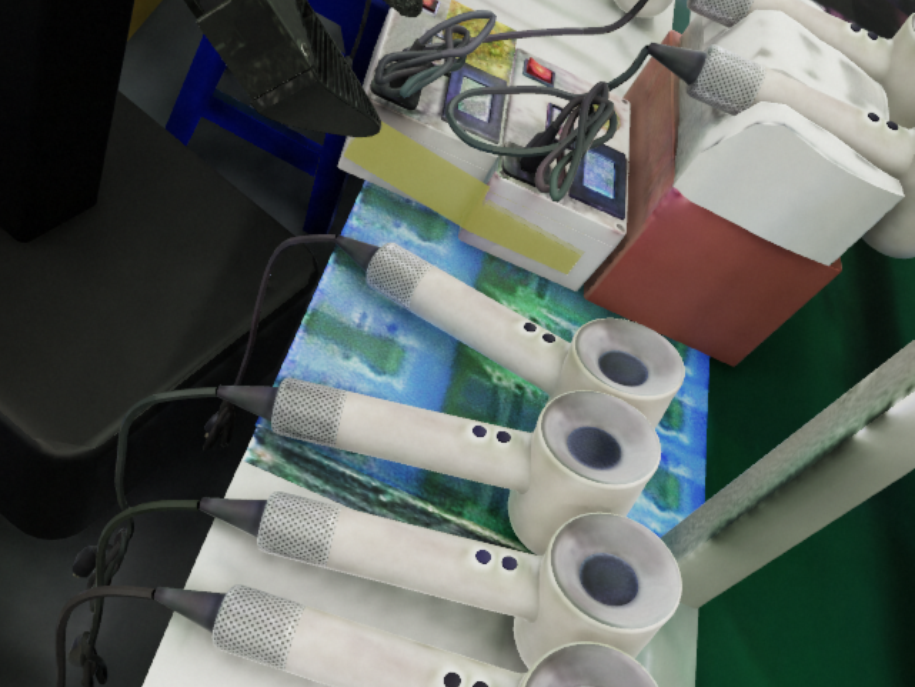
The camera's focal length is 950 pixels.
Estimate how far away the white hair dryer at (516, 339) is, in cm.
70.8
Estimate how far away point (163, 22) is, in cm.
217.8
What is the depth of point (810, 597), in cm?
75.2
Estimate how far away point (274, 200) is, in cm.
199.9
